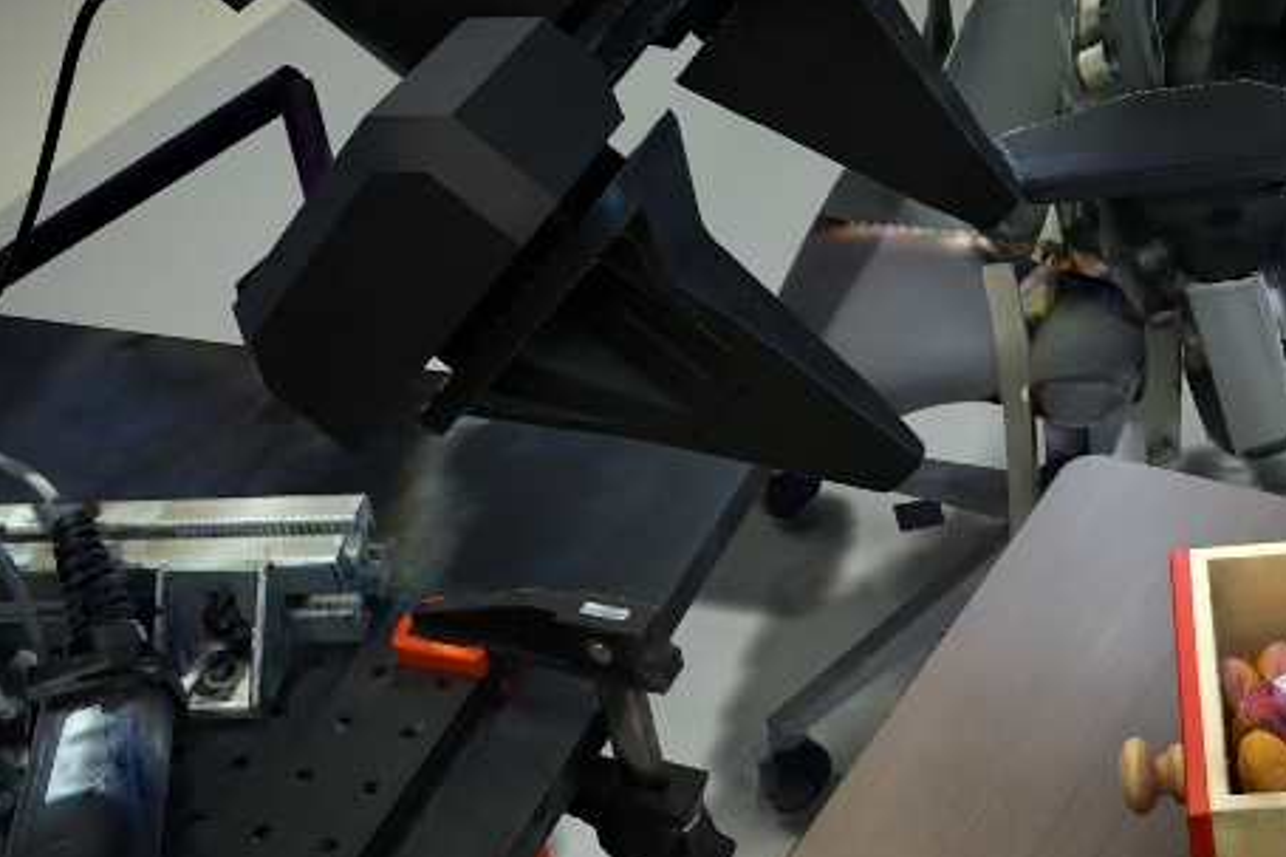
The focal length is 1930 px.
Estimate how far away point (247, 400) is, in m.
0.867
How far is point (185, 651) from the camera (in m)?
0.687
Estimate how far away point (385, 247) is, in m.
0.263
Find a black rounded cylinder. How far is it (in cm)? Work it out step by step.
Position in the image: (57, 824)
Endpoints: (25, 690), (189, 711)
Size in the image = sqrt((189 - 25)^2 + (711 - 690)^2) = 165 px
Real size ≈ 5.3 cm
Distance = focal length * real size / size in the image = 1930 * 5.3 / 165 = 62.0 cm
